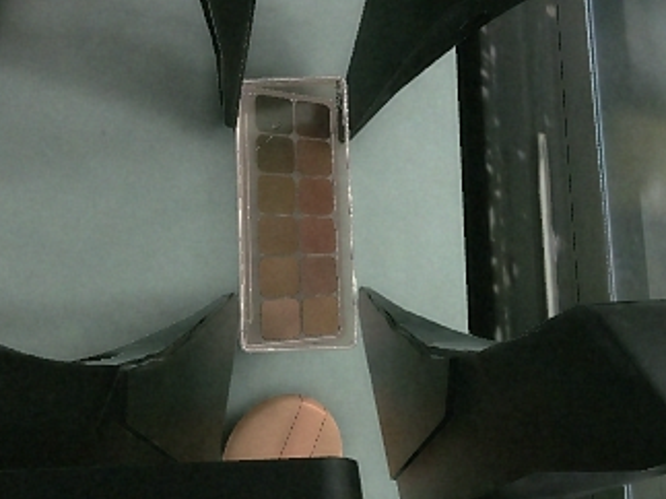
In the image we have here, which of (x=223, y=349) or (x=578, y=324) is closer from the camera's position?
(x=578, y=324)

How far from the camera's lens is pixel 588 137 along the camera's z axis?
282 millimetres

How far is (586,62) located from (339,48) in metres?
0.23

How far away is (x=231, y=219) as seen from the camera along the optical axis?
0.16 meters

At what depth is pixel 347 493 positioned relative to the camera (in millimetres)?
22

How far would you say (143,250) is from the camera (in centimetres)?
13.9

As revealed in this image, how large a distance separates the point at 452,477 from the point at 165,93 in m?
0.17

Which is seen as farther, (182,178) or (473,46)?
(473,46)

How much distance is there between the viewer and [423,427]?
0.07 metres

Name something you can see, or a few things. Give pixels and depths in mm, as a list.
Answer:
- brown eyeshadow palette (306,141): 151 mm

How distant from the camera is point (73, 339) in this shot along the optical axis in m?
0.12

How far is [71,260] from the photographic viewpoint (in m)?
0.13

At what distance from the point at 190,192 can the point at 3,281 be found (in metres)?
0.08

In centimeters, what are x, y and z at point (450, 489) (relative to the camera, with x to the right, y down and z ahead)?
(2.2, 4.6, 6.5)

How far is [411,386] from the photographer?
0.261 ft

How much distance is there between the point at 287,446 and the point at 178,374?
3.72 inches

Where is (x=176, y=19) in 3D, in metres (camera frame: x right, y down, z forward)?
(-0.077, -0.110, 0.152)

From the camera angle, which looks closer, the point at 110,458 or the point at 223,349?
the point at 110,458
